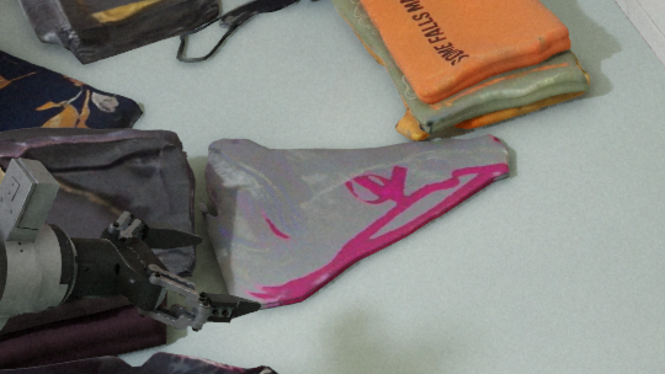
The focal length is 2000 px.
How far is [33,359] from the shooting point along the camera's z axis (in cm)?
191.5

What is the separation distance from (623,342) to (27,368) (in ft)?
1.830

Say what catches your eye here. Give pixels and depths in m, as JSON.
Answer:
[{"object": "gray folded garment", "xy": [267, 215], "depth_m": 2.010}]

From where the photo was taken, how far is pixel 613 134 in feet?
6.703

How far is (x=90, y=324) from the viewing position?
1907mm

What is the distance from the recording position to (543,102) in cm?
208.3

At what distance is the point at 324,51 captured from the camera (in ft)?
7.296

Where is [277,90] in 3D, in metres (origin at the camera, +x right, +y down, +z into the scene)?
(-0.060, -0.106, 2.187)

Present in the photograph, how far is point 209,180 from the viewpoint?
2053mm

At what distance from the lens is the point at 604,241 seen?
1934 mm

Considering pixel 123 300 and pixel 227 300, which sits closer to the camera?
pixel 227 300

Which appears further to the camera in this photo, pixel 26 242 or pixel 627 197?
pixel 627 197

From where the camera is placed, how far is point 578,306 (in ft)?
6.160

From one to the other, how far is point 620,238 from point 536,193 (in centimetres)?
10.8

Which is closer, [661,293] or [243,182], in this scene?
[661,293]

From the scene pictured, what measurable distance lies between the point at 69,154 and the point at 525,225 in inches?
18.13

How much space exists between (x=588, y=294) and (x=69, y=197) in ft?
1.683

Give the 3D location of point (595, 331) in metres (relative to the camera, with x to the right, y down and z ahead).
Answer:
(0.244, 0.134, 1.851)
